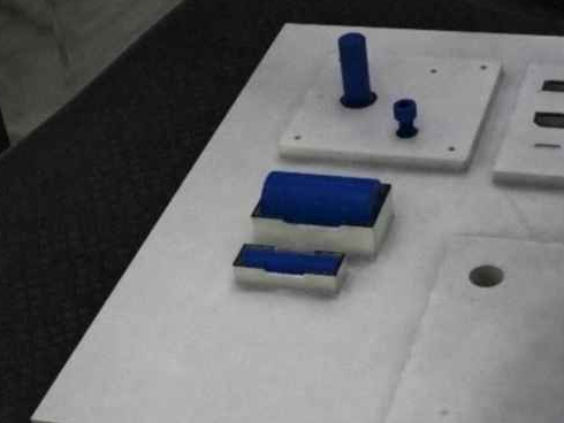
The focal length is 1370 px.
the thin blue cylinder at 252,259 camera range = 690 mm.
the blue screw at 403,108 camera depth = 764 mm.
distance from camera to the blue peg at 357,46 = 785 mm.
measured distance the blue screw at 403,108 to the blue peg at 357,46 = 49 mm.
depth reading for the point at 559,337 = 614 mm.
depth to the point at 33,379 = 668 mm.
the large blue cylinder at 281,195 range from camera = 706 mm.
